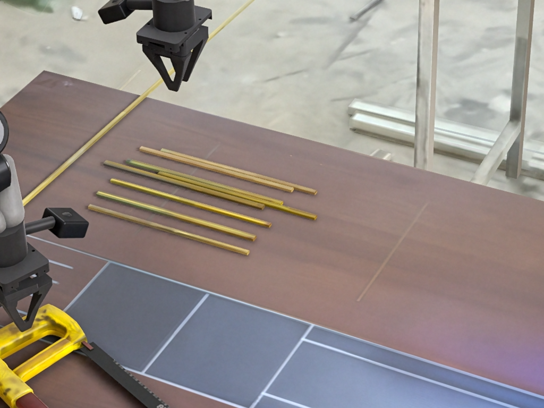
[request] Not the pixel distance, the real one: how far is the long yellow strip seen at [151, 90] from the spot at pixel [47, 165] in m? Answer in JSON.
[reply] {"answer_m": 0.23}
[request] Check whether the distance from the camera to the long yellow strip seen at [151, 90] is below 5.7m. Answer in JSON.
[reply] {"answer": true}
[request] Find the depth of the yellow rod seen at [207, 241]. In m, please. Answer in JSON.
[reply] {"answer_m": 2.20}
